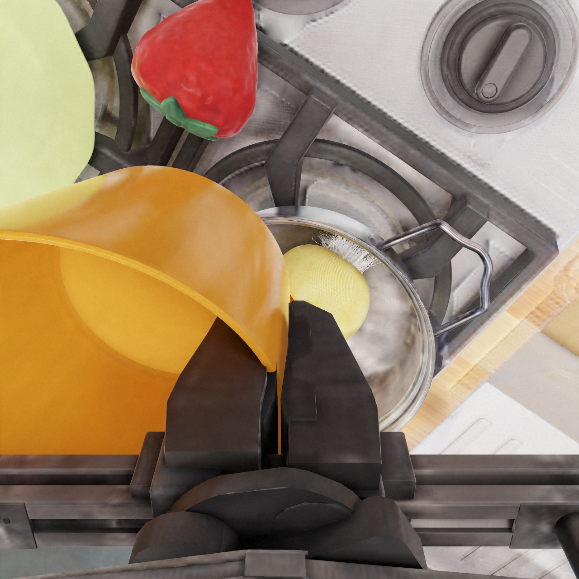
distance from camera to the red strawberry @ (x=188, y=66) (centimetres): 17.0
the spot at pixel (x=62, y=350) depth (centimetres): 15.6
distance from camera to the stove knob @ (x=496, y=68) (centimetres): 17.5
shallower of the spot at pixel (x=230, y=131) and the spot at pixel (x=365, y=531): spot at pixel (x=365, y=531)
